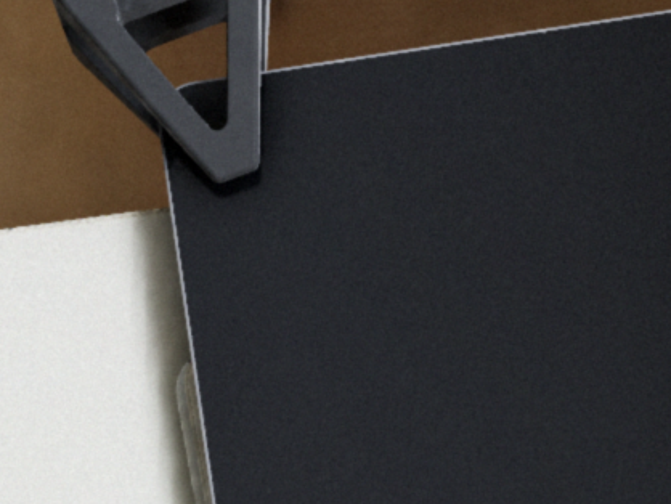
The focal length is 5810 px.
Depth reading at the point at (623, 398)?

approx. 1.80m

What is the depth value of the point at (309, 355)?

approx. 1.80m

Find the distance between the point at (440, 228) and the camera.

approx. 1.81m

Guess how far the point at (309, 363) is from the lens.

approx. 1.80m

In this picture, how far from the camera is the point at (310, 247)?

approx. 1.81m

Estimate how far the point at (474, 321) lies from the point at (440, 228) in the physical scene.

approx. 0.03m

